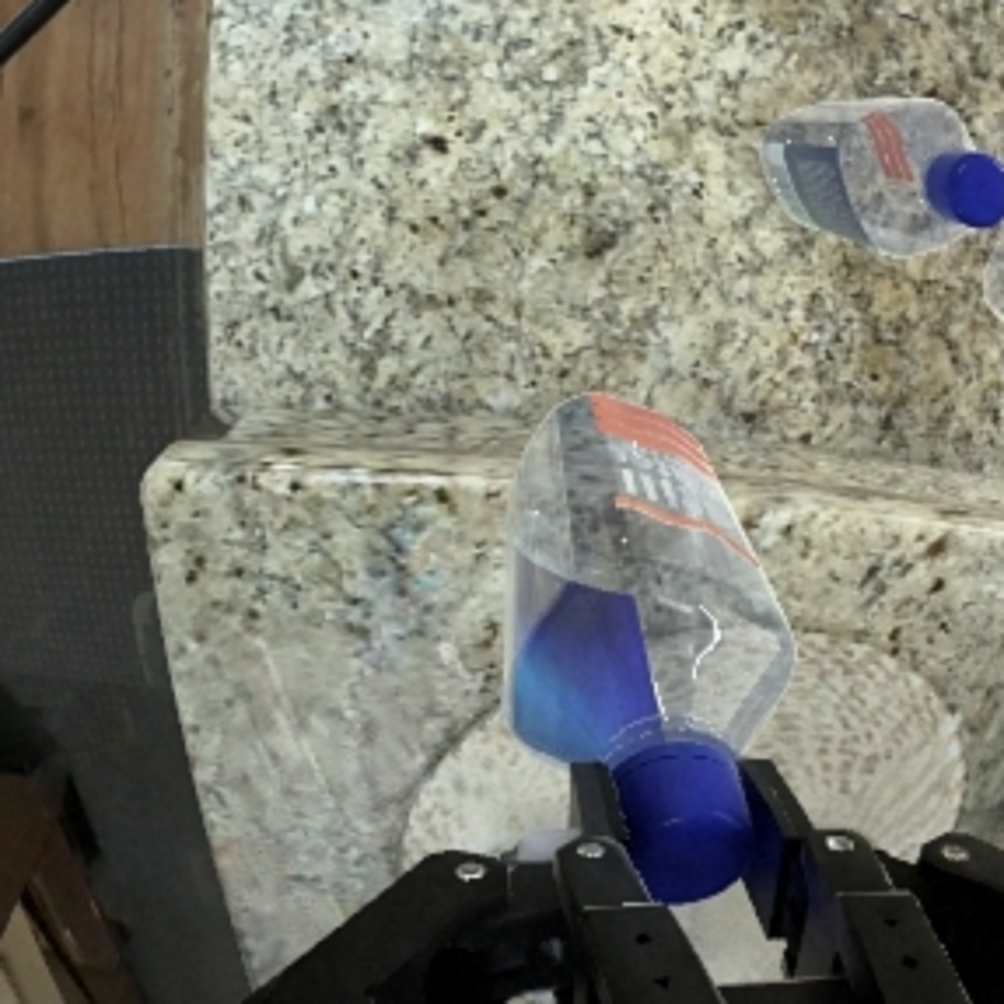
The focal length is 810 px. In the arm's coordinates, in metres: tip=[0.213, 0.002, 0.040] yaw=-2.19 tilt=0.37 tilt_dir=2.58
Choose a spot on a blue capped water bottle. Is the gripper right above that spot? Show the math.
Blue capped water bottle: pixel (851, 152)
Going straight down, the gripper lands at: (660, 780)
Gap right in the image ≈ 0.103 m
Gap up in the image ≈ 0.133 m
Image right, in the arm's axes = (cos(yaw), sin(yaw)) = (cos(-2.19), sin(-2.19)) = (-0.580, -0.814)
Image up, in the arm's axes = (-sin(yaw), cos(yaw)) = (0.814, -0.580)
Move = gap right × image right + gap up × image up = 0.103 × (-0.580, -0.814) + 0.133 × (0.814, -0.580) = (0.049, -0.161) m
New position = tip + move = (0.213, 0.002) + (0.049, -0.161) = (0.262, -0.159) m
Length of the move = √(0.049² + (-0.161)²) = 0.168 m
Lined up (within 0.02 m)? 0.168 ≥ 0.02, so no
